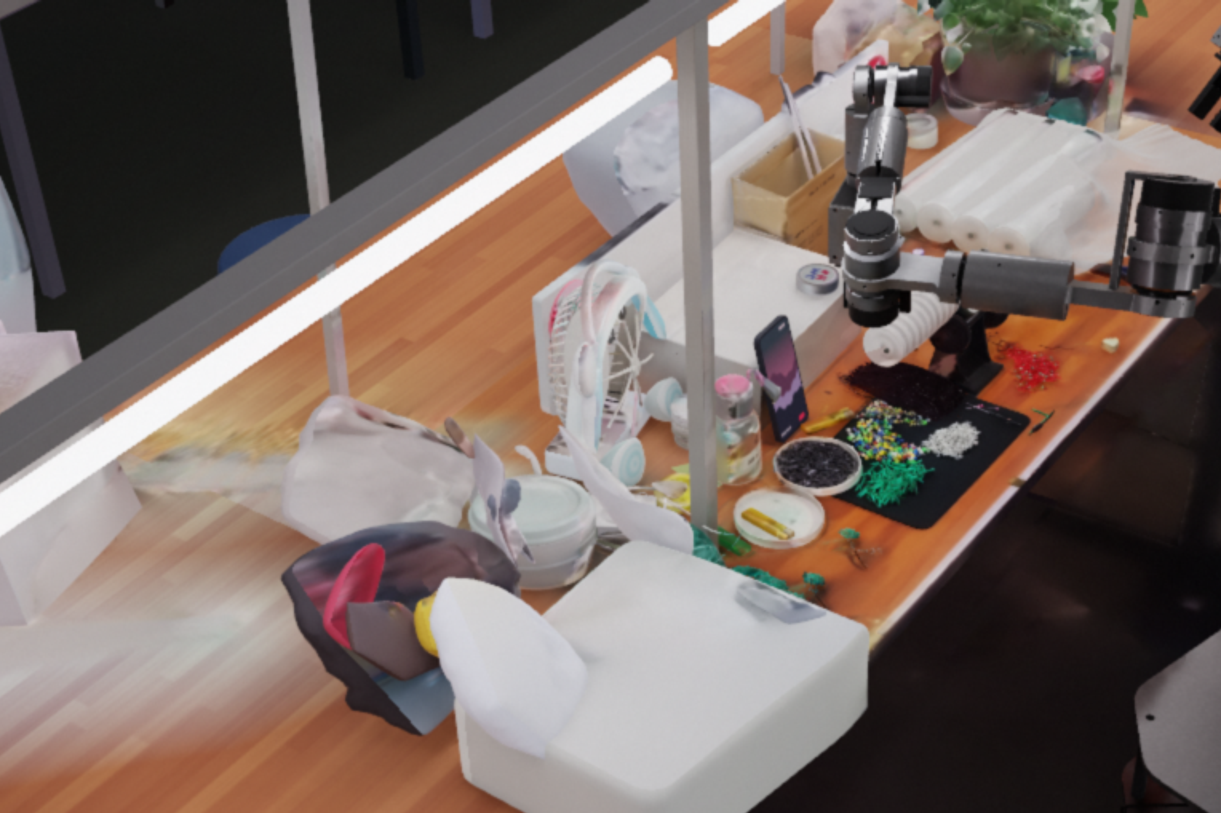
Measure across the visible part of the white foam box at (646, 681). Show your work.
True size ≈ 32.9 cm
Edge pixels: (567, 592), (756, 804)
Apparent size = √((756 - 567)² + (804 - 592)²) = 284 px
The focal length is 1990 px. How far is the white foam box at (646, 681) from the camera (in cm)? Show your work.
Distance from the camera = focal length · true size / apparent size = 1990 · 32.9 / 284 = 230.5 cm
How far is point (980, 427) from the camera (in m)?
2.718
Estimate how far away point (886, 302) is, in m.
2.294
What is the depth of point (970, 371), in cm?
280.0
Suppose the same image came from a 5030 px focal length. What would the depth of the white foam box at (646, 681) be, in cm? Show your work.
Distance from the camera = focal length · true size / apparent size = 5030 · 32.9 / 284 = 582.7 cm
